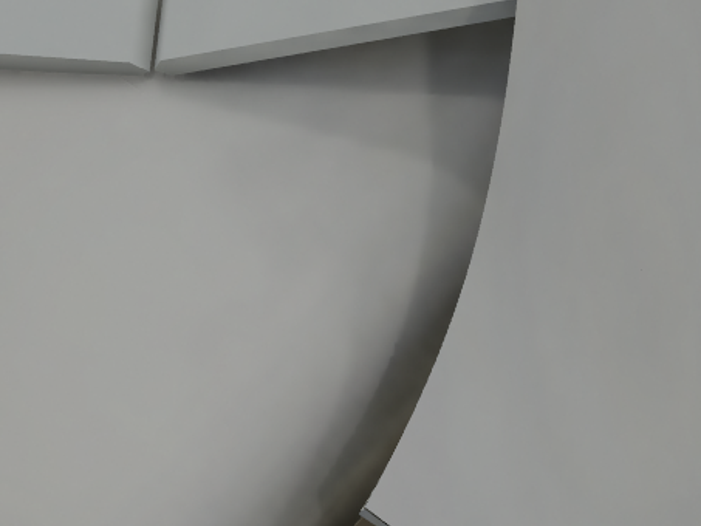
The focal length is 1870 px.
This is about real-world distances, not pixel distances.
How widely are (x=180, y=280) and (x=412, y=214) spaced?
10.8 centimetres

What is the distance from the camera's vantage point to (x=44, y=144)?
86.7cm

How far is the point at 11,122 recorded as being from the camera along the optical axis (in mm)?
873

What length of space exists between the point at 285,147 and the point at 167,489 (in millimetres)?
175

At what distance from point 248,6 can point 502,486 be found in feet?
0.858

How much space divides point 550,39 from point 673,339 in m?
0.134

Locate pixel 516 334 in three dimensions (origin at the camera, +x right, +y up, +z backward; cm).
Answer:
(6.8, -2.9, -76.7)

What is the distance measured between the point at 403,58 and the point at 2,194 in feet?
0.640

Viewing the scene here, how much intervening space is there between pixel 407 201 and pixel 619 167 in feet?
0.410

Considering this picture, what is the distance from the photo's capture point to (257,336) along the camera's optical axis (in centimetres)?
81.4

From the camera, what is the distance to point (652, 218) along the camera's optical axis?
2.454 ft

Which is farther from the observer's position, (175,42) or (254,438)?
(175,42)

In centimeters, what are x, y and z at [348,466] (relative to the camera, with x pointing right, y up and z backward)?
(-0.1, -9.3, -85.1)

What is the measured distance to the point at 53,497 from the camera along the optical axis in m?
0.776

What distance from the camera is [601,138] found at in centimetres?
76.0

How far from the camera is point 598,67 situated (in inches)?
29.99

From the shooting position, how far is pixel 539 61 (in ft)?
2.525

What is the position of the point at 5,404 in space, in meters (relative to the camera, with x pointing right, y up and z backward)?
(-0.146, -0.060, -0.801)

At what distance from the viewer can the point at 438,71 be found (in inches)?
34.76
